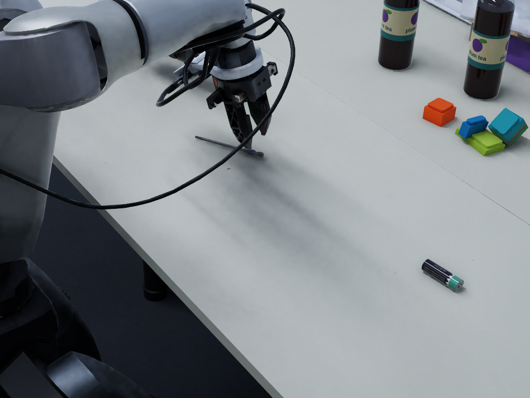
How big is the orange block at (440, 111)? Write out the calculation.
Physical size ≈ 4.4 cm
Edges: (426, 105), (454, 118)
Size in the image = √((454 - 426)² + (118 - 105)²) = 31 px
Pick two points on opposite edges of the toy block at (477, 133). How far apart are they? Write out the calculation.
Physical size ≈ 5.7 cm
Edges: (465, 121), (496, 152)
Size in the image = √((496 - 465)² + (152 - 121)²) = 44 px
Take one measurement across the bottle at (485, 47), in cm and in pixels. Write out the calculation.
Physical size ≈ 5.2 cm
Edges: (469, 45), (507, 51)
Size in the image = √((507 - 469)² + (51 - 45)²) = 38 px
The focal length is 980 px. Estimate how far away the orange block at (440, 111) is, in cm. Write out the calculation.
Depth = focal length · physical size / size in the image = 980 · 4.4 / 31 = 139.1 cm
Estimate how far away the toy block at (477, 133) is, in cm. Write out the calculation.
Depth = focal length · physical size / size in the image = 980 · 5.7 / 44 = 127.0 cm
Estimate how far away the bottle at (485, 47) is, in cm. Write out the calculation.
Depth = focal length · physical size / size in the image = 980 · 5.2 / 38 = 134.1 cm
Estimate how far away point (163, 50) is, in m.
0.87
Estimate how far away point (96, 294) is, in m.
2.21
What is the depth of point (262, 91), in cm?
117.3
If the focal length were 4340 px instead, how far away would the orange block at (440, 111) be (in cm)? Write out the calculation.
Depth = focal length · physical size / size in the image = 4340 · 4.4 / 31 = 616.0 cm
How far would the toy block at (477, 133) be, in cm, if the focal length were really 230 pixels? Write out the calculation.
Depth = focal length · physical size / size in the image = 230 · 5.7 / 44 = 29.8 cm
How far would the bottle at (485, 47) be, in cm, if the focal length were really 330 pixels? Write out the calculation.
Depth = focal length · physical size / size in the image = 330 · 5.2 / 38 = 45.2 cm
